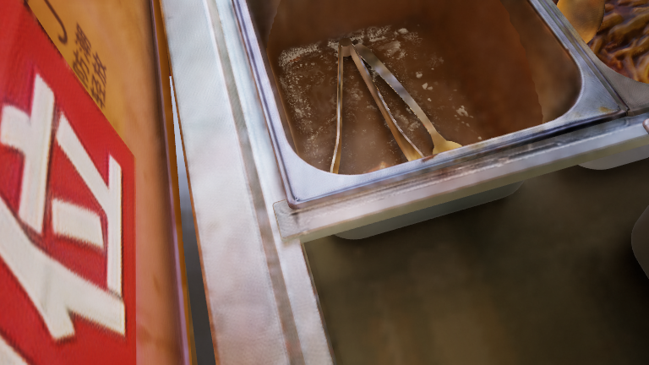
1. Along the camera's viewing axis, how much farther is point (548,266) than point (231,279) (cm)? Format: JSON
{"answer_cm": 15.5}
2. Where along the depth axis is point (177,18), counting from the camera (cm)? Format: JSON
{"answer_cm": 46.9}
3. Distance between point (398,17) and point (183,312) please
Report lengths in cm. Format: JSON
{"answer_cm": 45.5}
4. Distance between point (281,134) and point (231,279) please
Report lengths in cm. Format: JSON
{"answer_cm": 12.2}
5. From where the camera sits, does point (281,134) lie nearer than point (516,73)? Format: JSON
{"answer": true}
6. In this picture, how far from the camera is point (183,312) (cm)? Format: JSON
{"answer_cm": 36.9}
